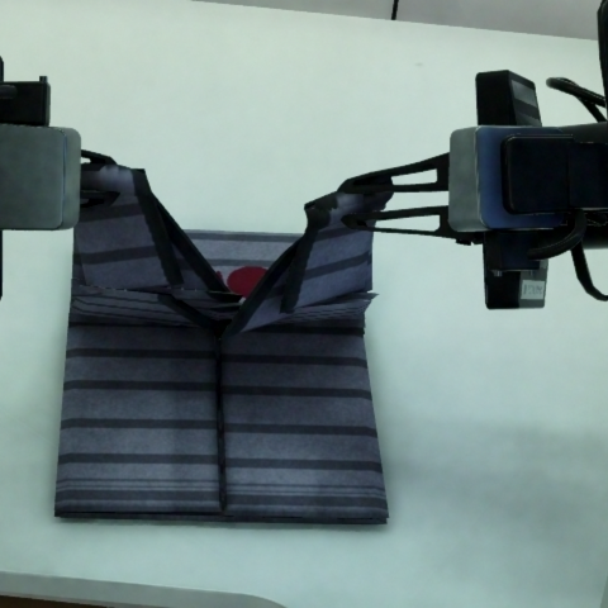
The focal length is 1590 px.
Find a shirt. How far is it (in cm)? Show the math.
Pixel: (253, 340)
Opposite edges: (67, 340), (364, 348)
Apparent size = sqrt((364 - 67)**2 + (348 - 340)**2) = 297 px
Physical size ~ 16.6 cm
Depth = focal length * physical size / apparent size = 1590 * 16.6 / 297 = 88.9 cm
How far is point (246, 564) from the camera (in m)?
0.778
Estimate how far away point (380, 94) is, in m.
1.119
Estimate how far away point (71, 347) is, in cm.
87.6
